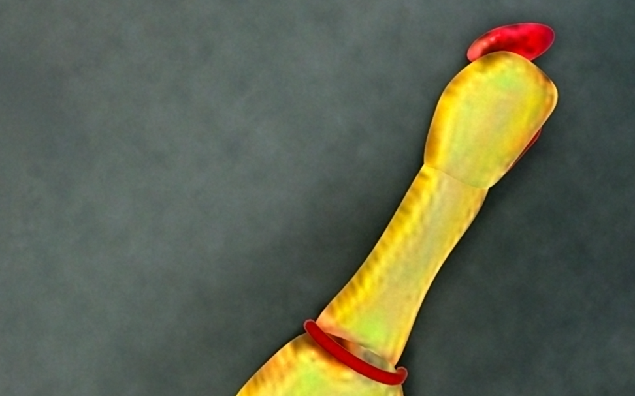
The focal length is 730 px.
### Tell me the distance from the viewpoint to point (343, 328).
approx. 29cm

### Please give distance of point (147, 4) from point (195, 268).
approx. 12cm

### From this vantage point, how far off is point (161, 344)?
approx. 33cm

### From where this photo was taken, how far away is point (195, 268)?
approx. 32cm

### distance camera point (588, 233)
approx. 32cm

### the depth at point (386, 237)?
approx. 30cm

